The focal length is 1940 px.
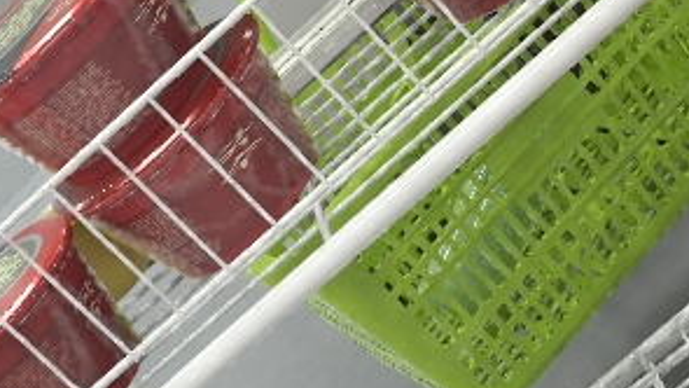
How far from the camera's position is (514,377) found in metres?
1.16

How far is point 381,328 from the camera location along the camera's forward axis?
111.3 cm

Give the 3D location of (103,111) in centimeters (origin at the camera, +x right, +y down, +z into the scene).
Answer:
(-9.8, -3.4, 78.9)

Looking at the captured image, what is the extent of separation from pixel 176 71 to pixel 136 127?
0.06 metres

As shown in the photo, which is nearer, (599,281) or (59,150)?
(59,150)

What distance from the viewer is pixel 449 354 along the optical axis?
44.61 inches

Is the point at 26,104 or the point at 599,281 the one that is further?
the point at 599,281

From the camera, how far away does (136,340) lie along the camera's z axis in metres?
0.83

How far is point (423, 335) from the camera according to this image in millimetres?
1122

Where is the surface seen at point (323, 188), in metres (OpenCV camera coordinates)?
(-0.008, -0.002, 0.764)

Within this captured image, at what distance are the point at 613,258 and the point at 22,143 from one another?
50.0cm

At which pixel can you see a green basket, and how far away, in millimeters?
(550, 122), 1128 millimeters

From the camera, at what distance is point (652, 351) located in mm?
1086

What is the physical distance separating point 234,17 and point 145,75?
6.9 centimetres

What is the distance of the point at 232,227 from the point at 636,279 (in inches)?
24.85

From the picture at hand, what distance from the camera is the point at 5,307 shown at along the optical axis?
0.78 meters

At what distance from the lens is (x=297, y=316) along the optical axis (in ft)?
5.88
